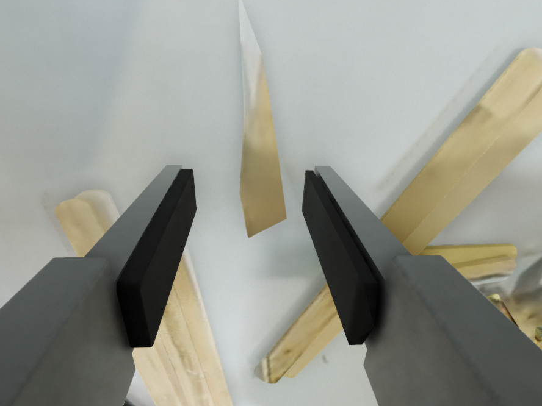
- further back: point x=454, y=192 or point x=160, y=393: Point x=160, y=393.
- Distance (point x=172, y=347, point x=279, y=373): 0.045 m.
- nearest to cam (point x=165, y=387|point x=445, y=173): Point x=445, y=173.
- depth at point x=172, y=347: 0.117 m.
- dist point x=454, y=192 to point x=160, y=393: 0.140 m.
